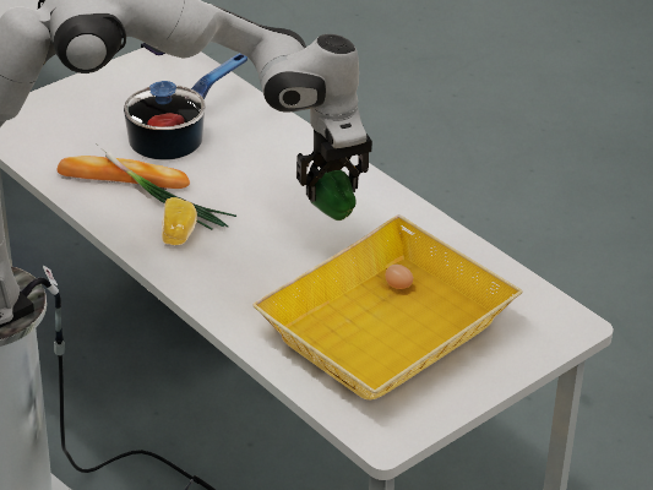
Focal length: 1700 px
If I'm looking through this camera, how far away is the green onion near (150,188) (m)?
3.50 m

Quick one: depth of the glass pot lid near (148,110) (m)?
3.59 m

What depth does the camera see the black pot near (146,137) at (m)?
3.57 m

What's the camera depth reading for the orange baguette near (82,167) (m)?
3.53 m

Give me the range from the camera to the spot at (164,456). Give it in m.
3.96 m

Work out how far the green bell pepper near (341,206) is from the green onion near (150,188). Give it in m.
0.49 m

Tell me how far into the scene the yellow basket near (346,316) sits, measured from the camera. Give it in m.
3.19 m

